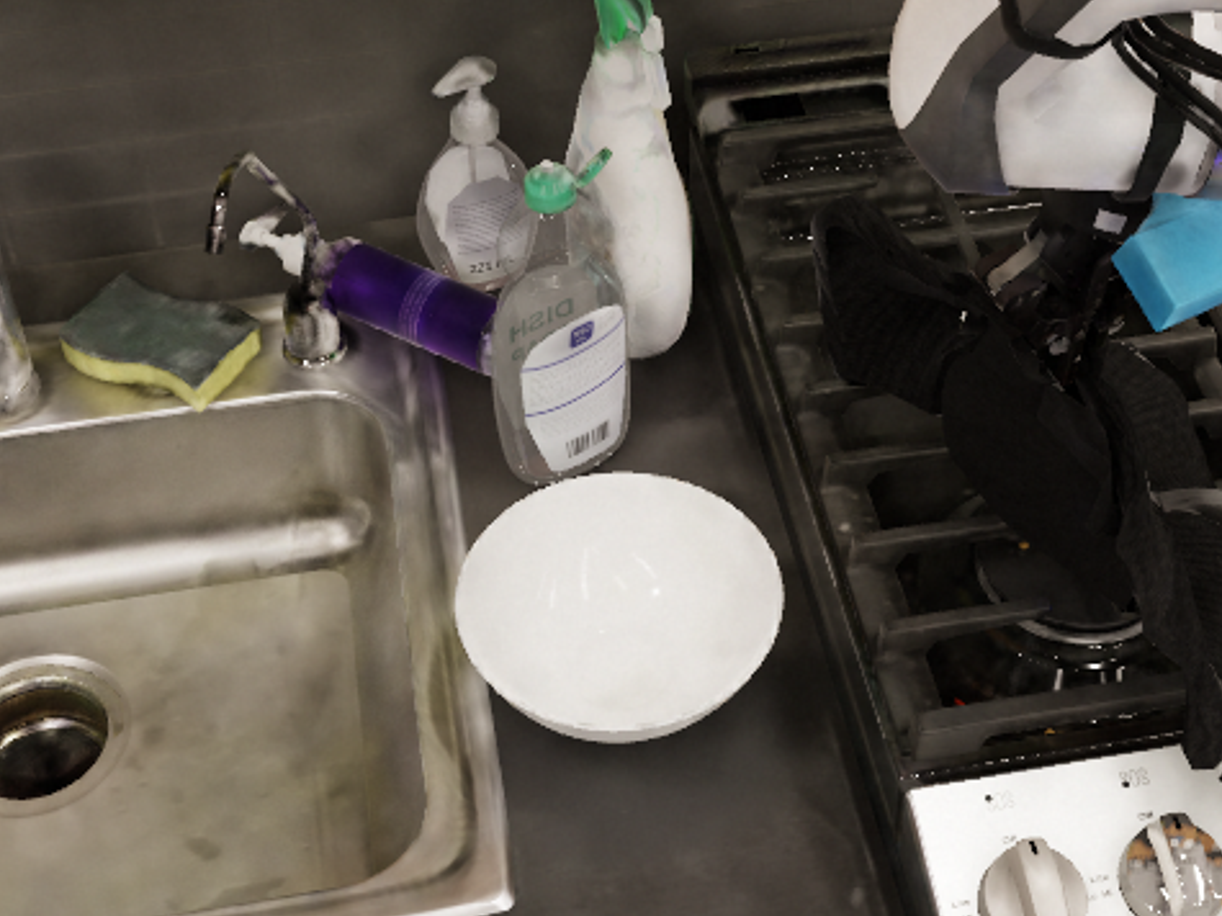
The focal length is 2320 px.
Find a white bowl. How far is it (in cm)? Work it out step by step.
Location: (662, 595)
Endpoints: (514, 706), (721, 499)
Apparent size = sqrt((721 - 514)**2 + (706 - 499)**2) = 293 px
Real size ~ 16.3 cm
Distance = focal length * real size / apparent size = 2320 * 16.3 / 293 = 129.1 cm
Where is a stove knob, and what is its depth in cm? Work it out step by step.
Location: (1156, 860)
Endpoints: (1136, 915), (1212, 838)
Apparent size = sqrt((1212 - 1136)**2 + (915 - 838)**2) = 108 px
Real size ~ 5.2 cm
Distance = focal length * real size / apparent size = 2320 * 5.2 / 108 = 111.7 cm
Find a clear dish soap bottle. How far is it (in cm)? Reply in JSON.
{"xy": [585, 397], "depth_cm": 137.5}
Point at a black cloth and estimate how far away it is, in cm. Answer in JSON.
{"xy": [1068, 482], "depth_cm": 115.4}
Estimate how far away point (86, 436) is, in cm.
146.1
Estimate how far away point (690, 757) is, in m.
1.250
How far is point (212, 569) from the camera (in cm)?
152.0
